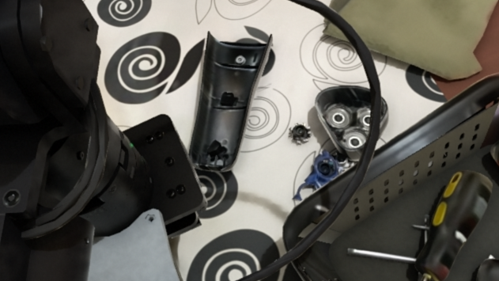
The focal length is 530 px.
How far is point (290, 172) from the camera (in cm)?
40.2
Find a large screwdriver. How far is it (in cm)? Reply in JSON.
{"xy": [444, 234], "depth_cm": 33.6}
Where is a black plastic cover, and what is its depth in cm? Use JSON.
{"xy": [231, 77], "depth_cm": 44.1}
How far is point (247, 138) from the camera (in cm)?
42.0
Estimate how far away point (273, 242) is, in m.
0.38
